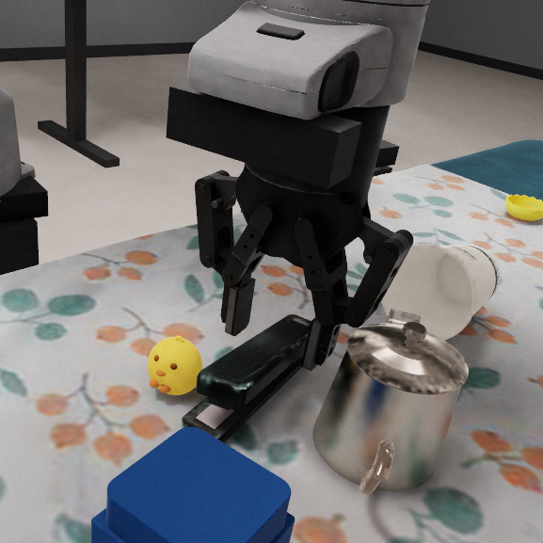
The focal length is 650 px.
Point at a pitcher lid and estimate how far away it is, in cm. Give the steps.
Pixel: (412, 348)
Edges: (354, 330), (462, 384)
Size in pixels = sqrt((462 - 354)**2 + (384 - 330)**2) = 121 px
Real size ~ 6.4 cm
Depth = focal length * real size / size in pixels = 650 * 6.4 / 121 = 34.4 cm
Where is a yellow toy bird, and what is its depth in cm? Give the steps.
Pixel: (169, 355)
Edges: (175, 337), (175, 395)
Size in pixels = 395 - 337 = 58 px
Real size ~ 3.6 cm
Depth = focal length * real size / size in pixels = 650 * 3.6 / 58 = 40.3 cm
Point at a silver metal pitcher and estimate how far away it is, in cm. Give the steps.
Pixel: (394, 438)
Edges: (320, 411), (442, 450)
Size in pixels = sqrt((442 - 320)**2 + (450 - 411)**2) = 128 px
Real size ~ 7.0 cm
Depth = focal length * real size / size in pixels = 650 * 7.0 / 128 = 35.5 cm
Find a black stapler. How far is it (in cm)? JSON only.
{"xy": [253, 361], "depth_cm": 39.3}
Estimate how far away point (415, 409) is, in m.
0.336
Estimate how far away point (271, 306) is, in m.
0.529
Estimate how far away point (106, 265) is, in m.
0.560
